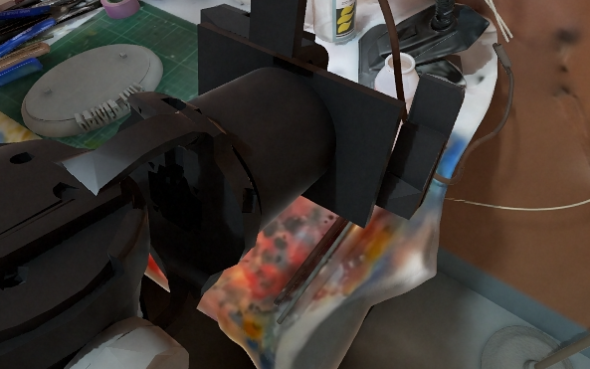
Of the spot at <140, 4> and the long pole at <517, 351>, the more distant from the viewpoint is the long pole at <517, 351>.
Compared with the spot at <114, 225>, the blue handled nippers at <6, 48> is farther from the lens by 0.435 metres.
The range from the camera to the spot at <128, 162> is 0.106 metres.
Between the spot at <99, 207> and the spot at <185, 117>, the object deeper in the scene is the spot at <185, 117>.
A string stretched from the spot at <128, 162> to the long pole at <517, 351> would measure 1.041 metres.
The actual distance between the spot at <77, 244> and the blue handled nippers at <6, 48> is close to 0.558 metres.
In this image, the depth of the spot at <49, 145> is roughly 0.111 metres.
